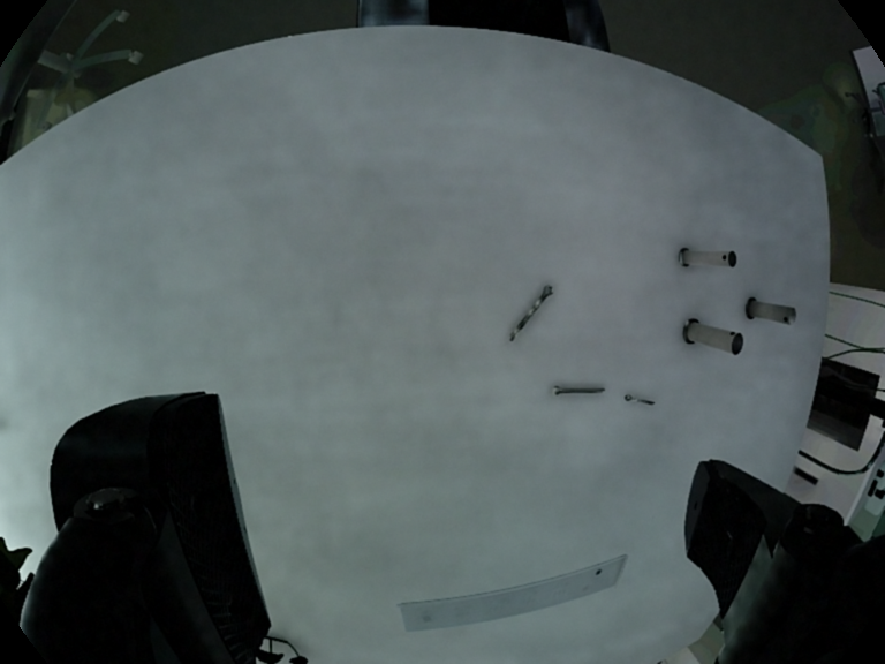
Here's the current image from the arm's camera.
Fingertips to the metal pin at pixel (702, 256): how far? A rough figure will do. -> 31 centimeters
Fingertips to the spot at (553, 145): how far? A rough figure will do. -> 27 centimeters
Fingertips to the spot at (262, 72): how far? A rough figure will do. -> 32 centimeters
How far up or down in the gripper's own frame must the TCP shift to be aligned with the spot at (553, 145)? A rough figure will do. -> 18 centimeters up
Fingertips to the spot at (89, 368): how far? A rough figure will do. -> 39 centimeters
